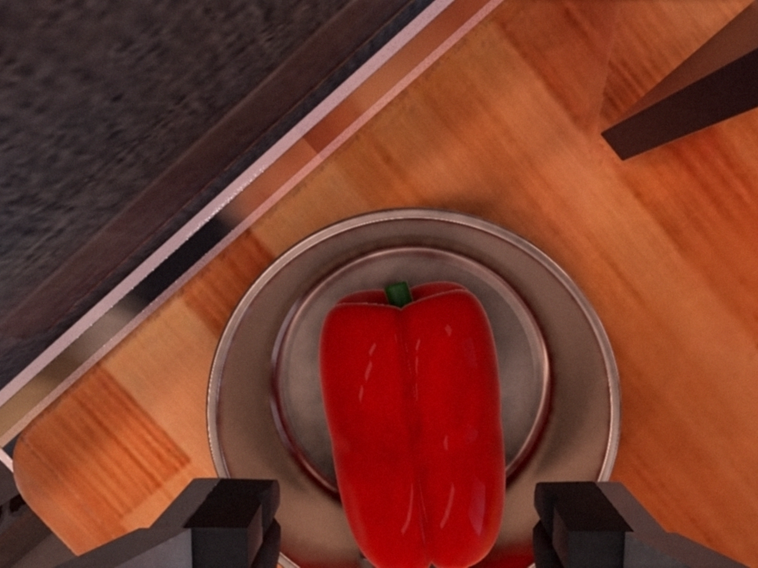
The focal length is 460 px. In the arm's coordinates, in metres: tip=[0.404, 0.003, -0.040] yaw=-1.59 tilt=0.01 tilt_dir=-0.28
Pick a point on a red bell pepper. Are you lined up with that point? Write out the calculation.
Red bell pepper: at (407, 426)
Where the gripper would land: (406, 475)
Gap right in the picture ≈ 0.000 m
Gap up in the picture ≈ 0.011 m
Picture right, in the arm's axes = (cos(yaw), sin(yaw)) = (cos(-1.59), sin(-1.59)) = (-0.019, -1.000)
Picture up, in the arm's axes = (-sin(yaw), cos(yaw)) = (1.000, -0.019)
Move = gap right · picture right + gap up · picture up = 0.000 · (-0.019, -1.000) + 0.011 · (1.000, -0.019) = (0.011, 0.000) m
Target = tip + move = (0.404, 0.003) + (0.011, 0.000) = (0.415, 0.003) m
Length of the move = √(0.011² + 0.000²) = 0.011 m
Lined up (within 0.02 m)? 0.011 < 0.02, so yes
